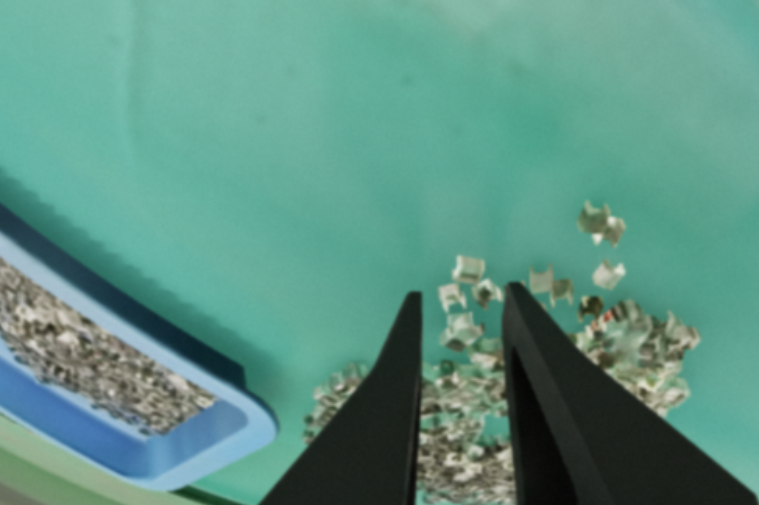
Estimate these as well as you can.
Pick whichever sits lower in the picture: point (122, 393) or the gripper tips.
point (122, 393)
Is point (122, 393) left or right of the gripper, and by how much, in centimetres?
left by 11.8
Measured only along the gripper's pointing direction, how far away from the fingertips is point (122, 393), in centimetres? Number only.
0.6
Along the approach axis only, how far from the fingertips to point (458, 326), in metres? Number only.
0.007
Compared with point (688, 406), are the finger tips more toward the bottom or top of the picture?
top
